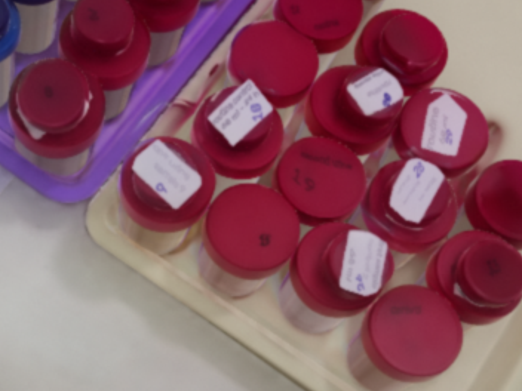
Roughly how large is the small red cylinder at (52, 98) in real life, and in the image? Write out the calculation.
Actual size ≈ 4.3 cm
Edge pixels: (52, 59), (52, 132)
Size in the image = 132 - 59 = 73 px
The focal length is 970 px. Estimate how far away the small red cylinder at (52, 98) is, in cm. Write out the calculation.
Distance from the camera = focal length * actual size / size in the image = 970 * 4.3 / 73 = 57.1 cm
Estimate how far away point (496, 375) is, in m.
0.58
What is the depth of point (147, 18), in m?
0.58
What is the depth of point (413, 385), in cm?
58.6
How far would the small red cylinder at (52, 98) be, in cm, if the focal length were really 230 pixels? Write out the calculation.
Distance from the camera = focal length * actual size / size in the image = 230 * 4.3 / 73 = 13.5 cm
